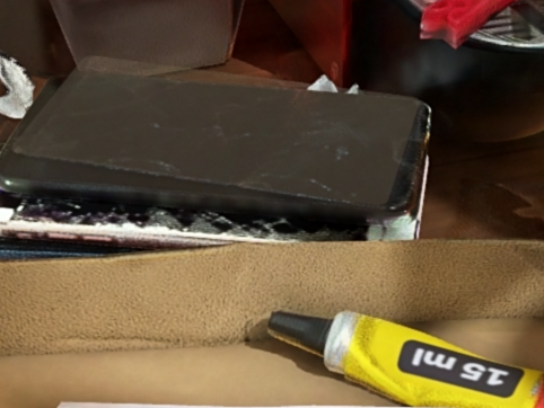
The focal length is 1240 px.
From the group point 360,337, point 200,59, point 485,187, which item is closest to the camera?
point 360,337

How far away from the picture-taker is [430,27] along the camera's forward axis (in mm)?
459

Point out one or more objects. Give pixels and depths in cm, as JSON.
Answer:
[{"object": "yellow glue tube", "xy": [406, 378], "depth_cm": 37.0}, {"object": "black phone", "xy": [25, 167], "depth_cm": 45.2}, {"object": "dark rounded rectangular slab", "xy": [332, 125], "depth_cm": 46.8}]

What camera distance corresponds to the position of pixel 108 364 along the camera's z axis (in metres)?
0.399

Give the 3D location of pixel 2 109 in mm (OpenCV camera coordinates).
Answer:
(-115, -40, 535)

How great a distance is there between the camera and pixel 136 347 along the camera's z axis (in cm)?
40.4

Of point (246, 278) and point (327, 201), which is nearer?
point (246, 278)

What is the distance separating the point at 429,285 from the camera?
39.6 centimetres

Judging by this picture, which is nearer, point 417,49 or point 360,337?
point 360,337

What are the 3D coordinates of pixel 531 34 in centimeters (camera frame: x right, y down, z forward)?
(9.8, -6.4, 46.2)

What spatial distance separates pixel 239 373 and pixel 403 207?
0.273ft

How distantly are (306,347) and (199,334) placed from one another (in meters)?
0.037

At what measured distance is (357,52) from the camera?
1.751 feet

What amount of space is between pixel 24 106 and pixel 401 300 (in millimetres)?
211

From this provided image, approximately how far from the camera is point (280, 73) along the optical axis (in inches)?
22.13

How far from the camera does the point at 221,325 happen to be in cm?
40.1

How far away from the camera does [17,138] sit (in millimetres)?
467

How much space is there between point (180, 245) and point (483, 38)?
0.138 m
